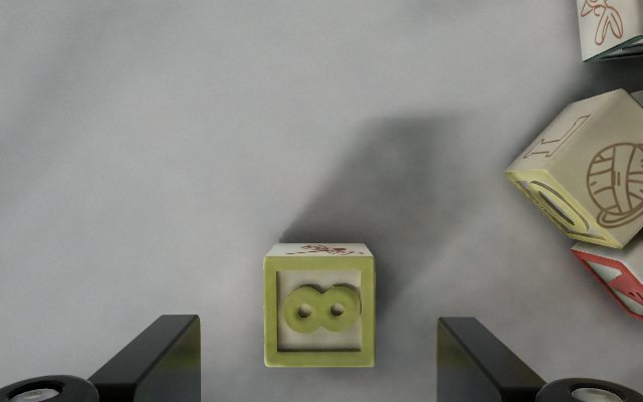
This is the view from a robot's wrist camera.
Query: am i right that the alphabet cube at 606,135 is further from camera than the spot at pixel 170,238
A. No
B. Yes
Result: A
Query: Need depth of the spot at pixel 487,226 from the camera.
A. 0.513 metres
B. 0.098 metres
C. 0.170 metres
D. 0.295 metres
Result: C
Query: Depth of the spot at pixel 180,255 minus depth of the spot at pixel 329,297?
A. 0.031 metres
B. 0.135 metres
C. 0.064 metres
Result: A
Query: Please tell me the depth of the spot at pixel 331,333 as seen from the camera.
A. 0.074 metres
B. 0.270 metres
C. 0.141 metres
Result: C
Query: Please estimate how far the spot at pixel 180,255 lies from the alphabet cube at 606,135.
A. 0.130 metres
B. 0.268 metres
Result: A
